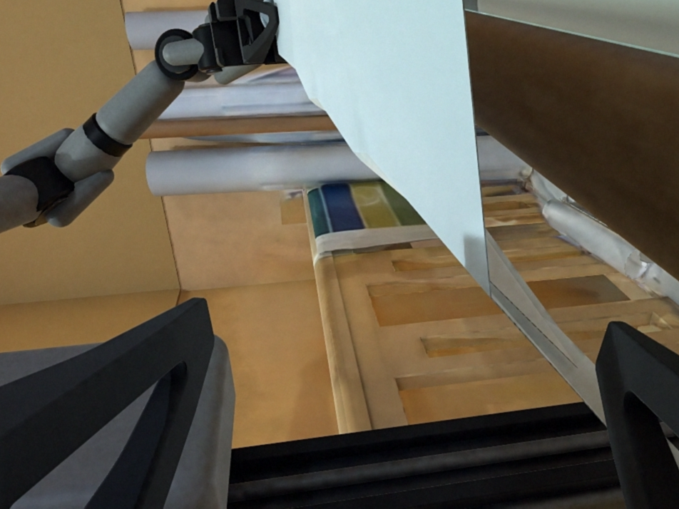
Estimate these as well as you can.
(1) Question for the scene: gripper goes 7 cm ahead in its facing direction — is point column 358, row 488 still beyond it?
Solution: yes
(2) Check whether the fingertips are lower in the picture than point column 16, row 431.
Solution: no
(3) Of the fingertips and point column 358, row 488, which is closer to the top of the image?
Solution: the fingertips
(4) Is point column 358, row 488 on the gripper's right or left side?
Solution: left
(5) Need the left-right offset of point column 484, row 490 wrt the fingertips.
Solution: right by 7.9 cm
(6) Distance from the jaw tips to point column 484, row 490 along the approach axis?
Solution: 17.4 cm
